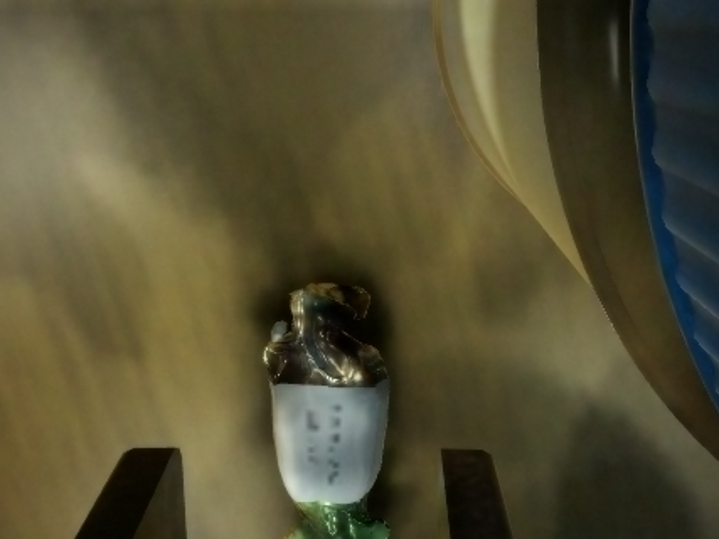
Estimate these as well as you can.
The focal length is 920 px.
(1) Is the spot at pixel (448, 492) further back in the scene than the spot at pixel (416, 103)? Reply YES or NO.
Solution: NO
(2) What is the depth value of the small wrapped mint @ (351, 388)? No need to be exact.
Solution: 6 inches
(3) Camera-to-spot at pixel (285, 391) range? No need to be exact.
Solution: 6 inches
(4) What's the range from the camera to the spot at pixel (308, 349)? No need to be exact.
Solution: 6 inches
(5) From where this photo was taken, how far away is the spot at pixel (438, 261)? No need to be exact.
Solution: 6 inches
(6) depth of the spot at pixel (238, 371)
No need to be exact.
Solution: 6 inches
